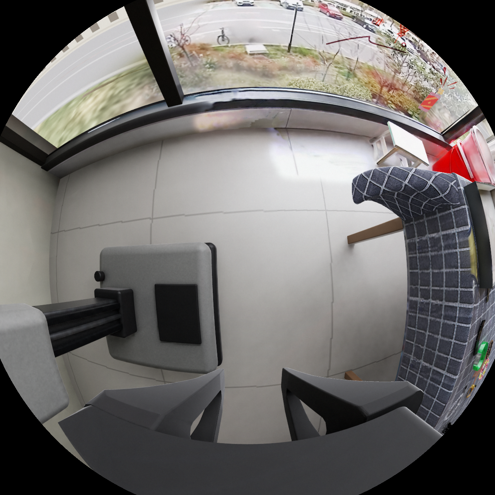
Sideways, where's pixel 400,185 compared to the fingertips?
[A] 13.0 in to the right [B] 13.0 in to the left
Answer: A
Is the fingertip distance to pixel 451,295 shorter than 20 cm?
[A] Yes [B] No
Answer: B
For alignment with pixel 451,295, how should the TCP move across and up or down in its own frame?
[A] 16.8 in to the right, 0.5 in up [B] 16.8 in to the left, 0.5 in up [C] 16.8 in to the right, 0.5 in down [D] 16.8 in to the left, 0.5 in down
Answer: C
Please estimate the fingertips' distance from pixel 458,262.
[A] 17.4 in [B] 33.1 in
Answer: A
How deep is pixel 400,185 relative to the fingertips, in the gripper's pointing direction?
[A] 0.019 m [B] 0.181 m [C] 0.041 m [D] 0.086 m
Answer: B
